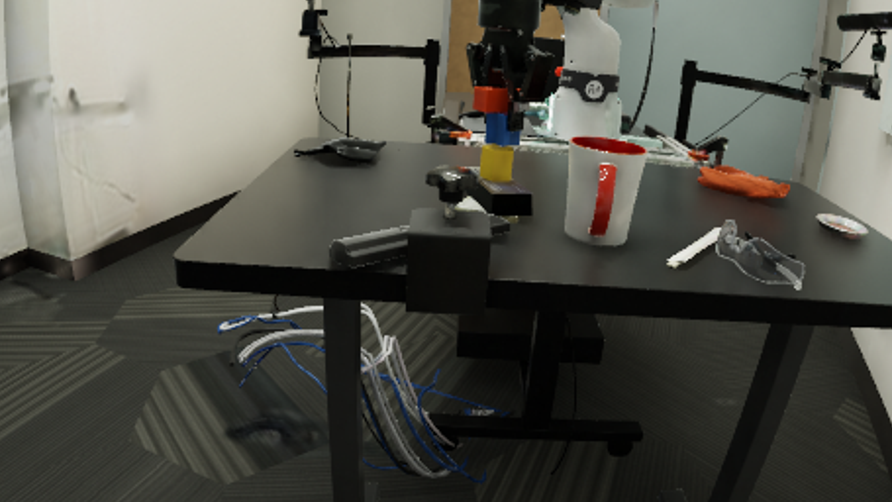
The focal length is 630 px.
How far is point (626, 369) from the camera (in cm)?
210.7
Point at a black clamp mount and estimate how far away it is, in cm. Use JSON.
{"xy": [451, 236], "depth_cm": 56.7}
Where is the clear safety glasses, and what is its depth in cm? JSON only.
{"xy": [765, 255], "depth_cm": 63.8}
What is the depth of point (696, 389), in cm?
201.0
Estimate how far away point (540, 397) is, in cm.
156.8
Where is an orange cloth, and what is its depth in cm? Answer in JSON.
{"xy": [742, 187], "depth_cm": 97.0}
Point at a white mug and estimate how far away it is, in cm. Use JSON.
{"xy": [618, 171], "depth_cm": 65.4}
